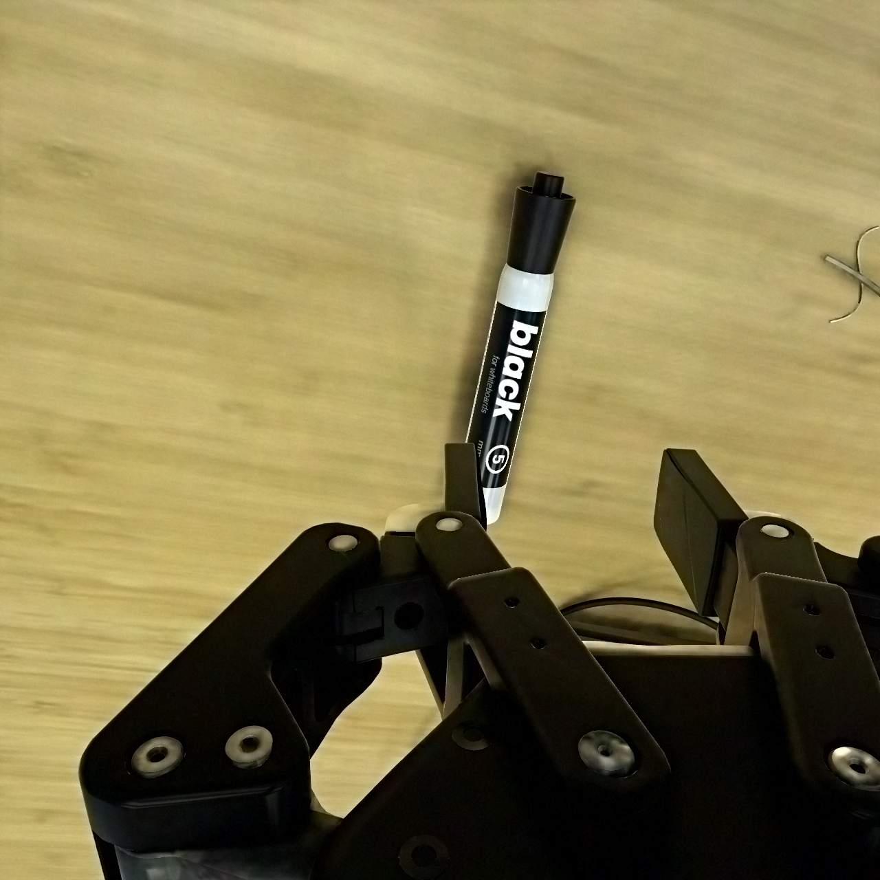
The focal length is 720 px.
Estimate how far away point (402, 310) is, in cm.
24.0
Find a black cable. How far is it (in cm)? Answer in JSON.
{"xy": [618, 600], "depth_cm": 30.1}
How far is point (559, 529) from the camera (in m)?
0.291
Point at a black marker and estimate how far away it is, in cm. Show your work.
Position in the image: (512, 315)
Edge pixels: (476, 389), (526, 399)
Size in the image = √((526 - 476)² + (399 - 389)²) = 51 px
True size ≈ 1.7 cm
Distance = focal length · true size / size in the image = 720 · 1.7 / 51 = 24.0 cm
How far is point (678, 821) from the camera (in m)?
0.074
